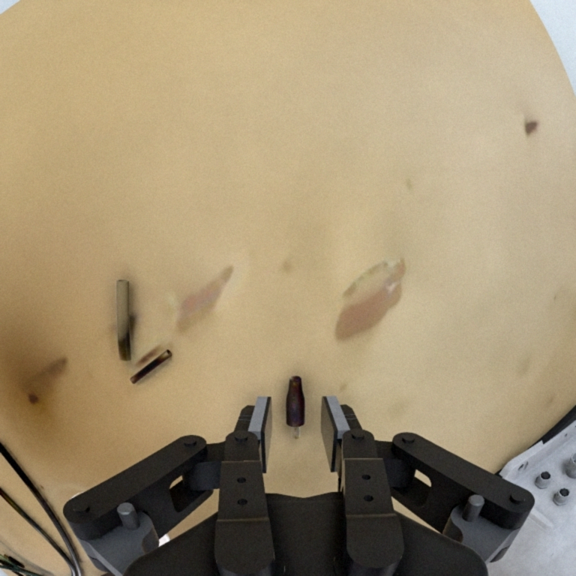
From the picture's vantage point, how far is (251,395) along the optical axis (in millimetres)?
152

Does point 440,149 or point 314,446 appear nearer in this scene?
point 440,149

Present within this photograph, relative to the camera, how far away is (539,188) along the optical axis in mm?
154

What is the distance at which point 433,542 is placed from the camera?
45 millimetres

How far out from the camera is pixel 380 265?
0.149 m

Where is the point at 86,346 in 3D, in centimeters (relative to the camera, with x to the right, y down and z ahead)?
(-11.4, 3.3, 13.8)

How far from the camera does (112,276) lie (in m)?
0.134

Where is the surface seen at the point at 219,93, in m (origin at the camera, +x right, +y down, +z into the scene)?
(-0.035, -0.100, 0.125)

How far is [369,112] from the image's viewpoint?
135mm

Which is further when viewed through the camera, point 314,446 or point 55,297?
point 314,446

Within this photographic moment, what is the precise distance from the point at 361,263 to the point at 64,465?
0.831 ft

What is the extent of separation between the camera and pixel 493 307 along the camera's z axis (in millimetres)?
162

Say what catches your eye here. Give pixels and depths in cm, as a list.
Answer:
- sleeve (125, 336): 13.4 cm
- black cable (62, 533): 15.3 cm

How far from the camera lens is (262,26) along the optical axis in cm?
12.0

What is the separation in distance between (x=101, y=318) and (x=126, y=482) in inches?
3.86

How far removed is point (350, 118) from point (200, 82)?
0.081 metres

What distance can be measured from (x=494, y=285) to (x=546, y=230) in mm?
74
